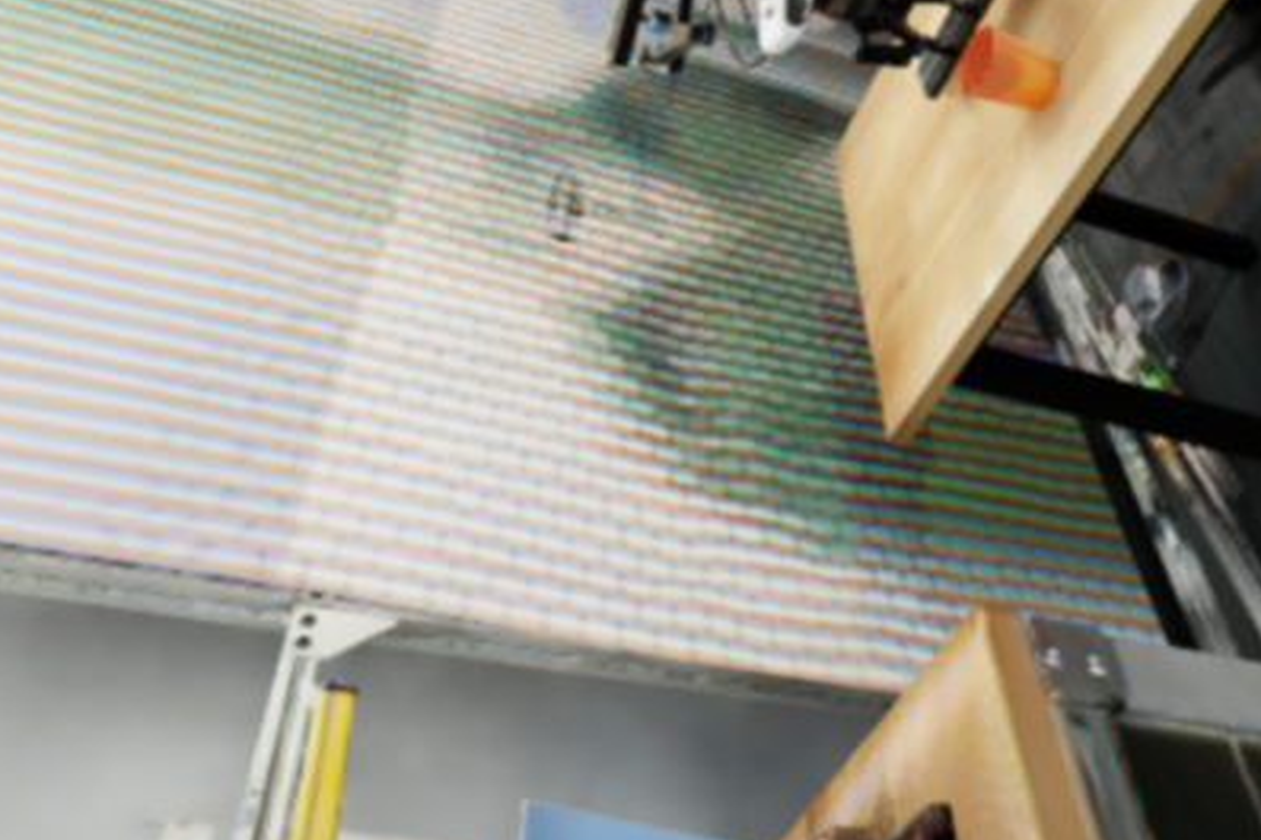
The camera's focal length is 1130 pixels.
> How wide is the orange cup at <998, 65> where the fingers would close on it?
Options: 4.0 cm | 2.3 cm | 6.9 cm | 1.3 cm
6.9 cm
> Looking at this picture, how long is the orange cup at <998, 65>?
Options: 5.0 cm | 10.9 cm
10.9 cm
